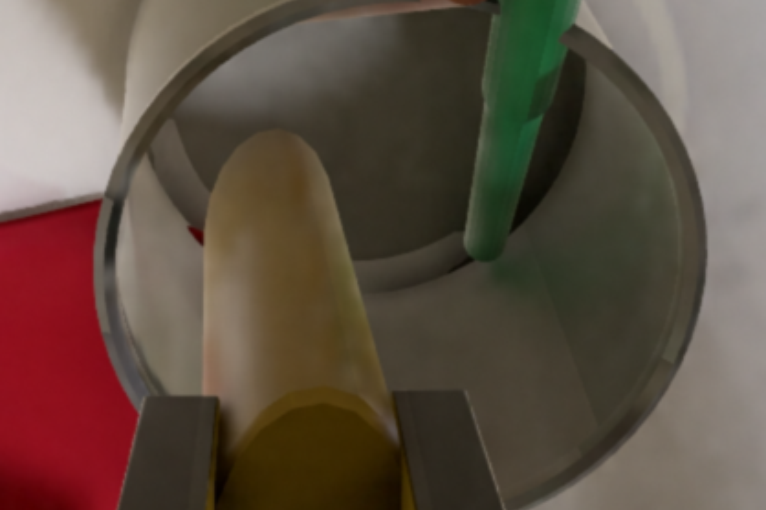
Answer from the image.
State the lateral offset of the green stick @ (495, 206) with respect to the gripper tips. In cm, please. 3.7cm right
How far does the TCP still need to travel forward to reach the level of the green stick @ (495, 206) in cm? Around 11.8cm
